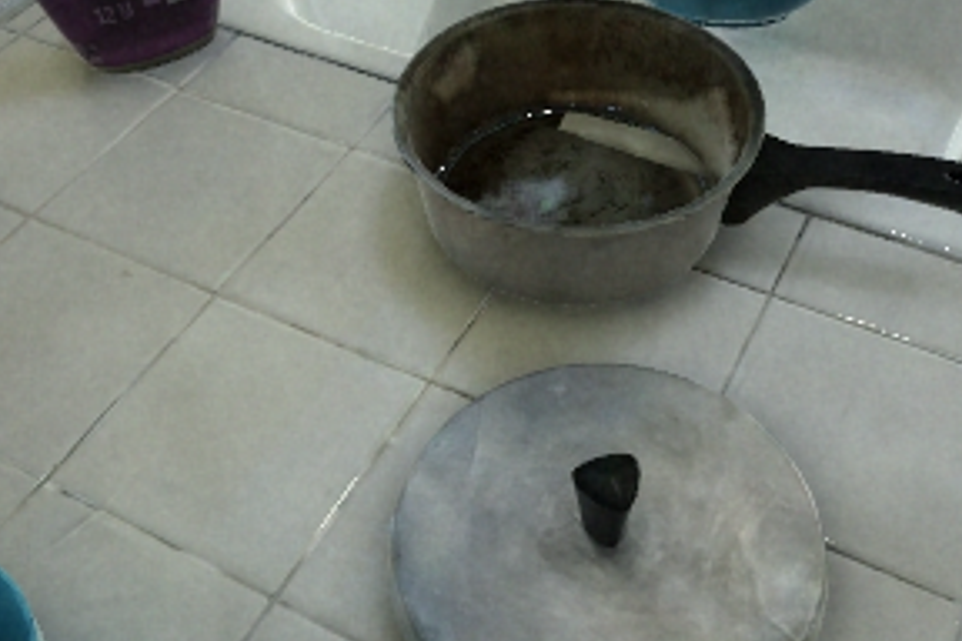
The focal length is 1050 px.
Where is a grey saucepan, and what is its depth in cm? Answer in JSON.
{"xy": [616, 218], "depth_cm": 49.7}
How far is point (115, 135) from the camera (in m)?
0.54
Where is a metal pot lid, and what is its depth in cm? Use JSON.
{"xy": [663, 555], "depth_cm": 36.0}
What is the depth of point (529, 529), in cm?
36.7
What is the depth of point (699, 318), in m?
0.46
